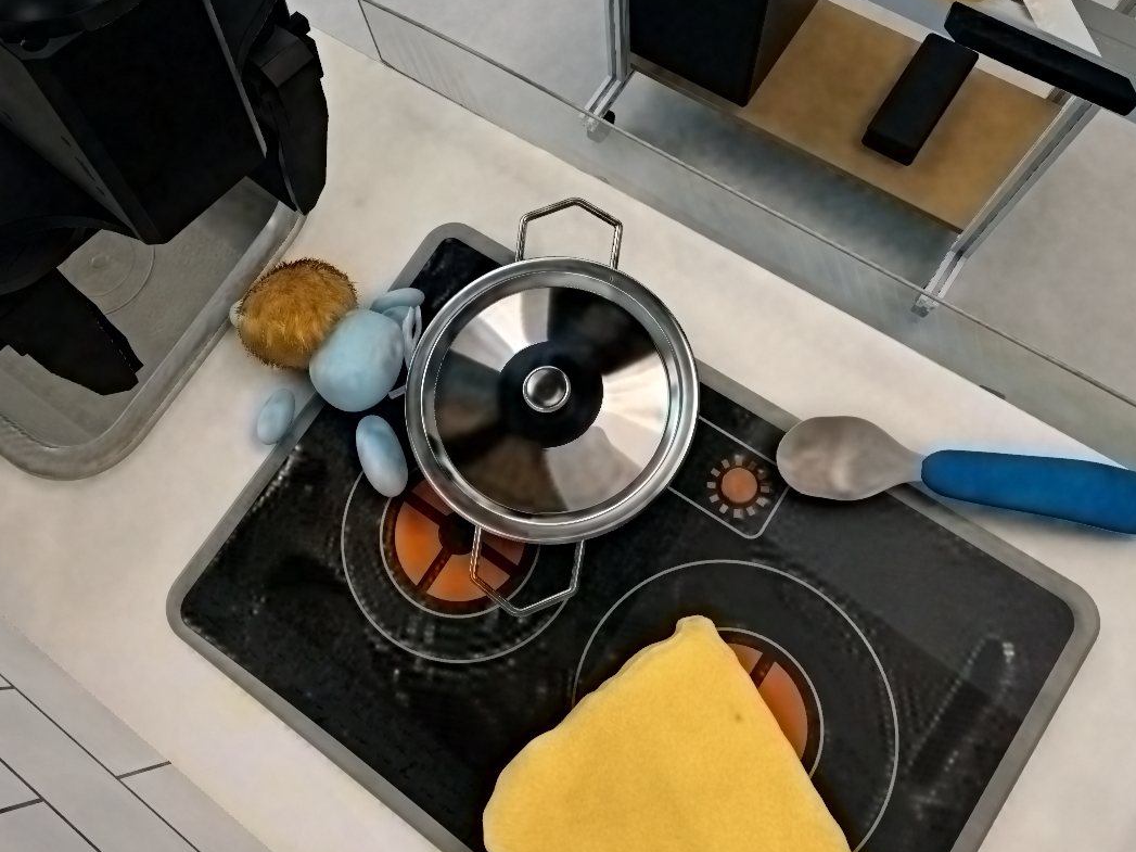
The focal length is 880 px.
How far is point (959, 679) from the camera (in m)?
0.294
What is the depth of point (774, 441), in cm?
32.2
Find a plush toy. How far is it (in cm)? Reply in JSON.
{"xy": [319, 306], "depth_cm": 32.7}
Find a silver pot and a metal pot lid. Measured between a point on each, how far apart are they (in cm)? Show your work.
Silver pot: at (676, 340), depth ≈ 30.4 cm
Metal pot lid: at (506, 396), depth ≈ 30.7 cm
Offset in the image plane ≈ 6.2 cm
Depth offset = 30.7 - 30.4 = 0.3 cm
Total distance = √(offset in the image plane² + depth offset²) = √(6.2² + 0.3²) = 6.2 cm
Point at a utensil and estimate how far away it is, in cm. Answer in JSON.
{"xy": [845, 469], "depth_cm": 31.3}
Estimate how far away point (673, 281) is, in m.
0.347
